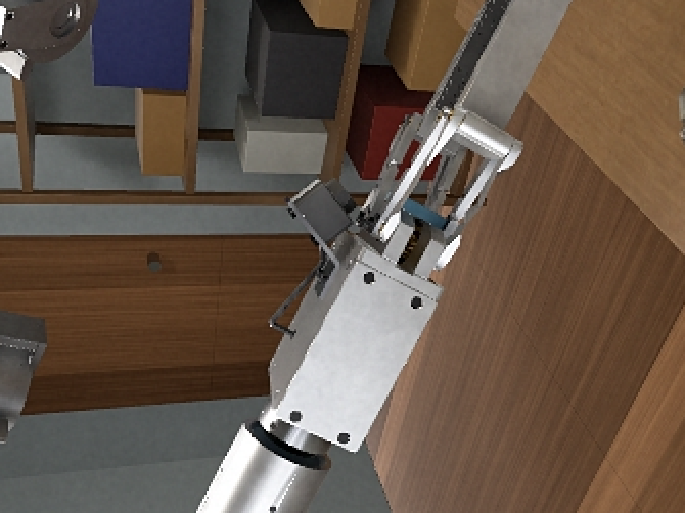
- Is it pixel <628, 92> or pixel <101, 23> that's farther from the camera?
- Pixel <101, 23>
- From the camera, how far is pixel <598, 417>? No need to be exact. Say it as you would aloud.
- Two hundred two centimetres
- Pixel <602, 213> and pixel <598, 417>: distance? No need to be exact. Say it as you would aloud.
- Fifty-three centimetres
- Report the depth value at pixel <585, 193>. No need to be exact. Say it as you would aloud.
- Two hundred seven centimetres
- Calculate the distance from pixel <303, 197> to pixel <585, 193>. No need to be exact. Say it as you would aloud.
- One hundred eighty-four centimetres
- How far is pixel <596, 109> from me, looking through this camera? No need to be exact. Say it as you would aloud.
- Seventy-seven centimetres
- Of pixel <303, 197> and pixel <602, 213>, which has the smaller depth?
- Pixel <303, 197>
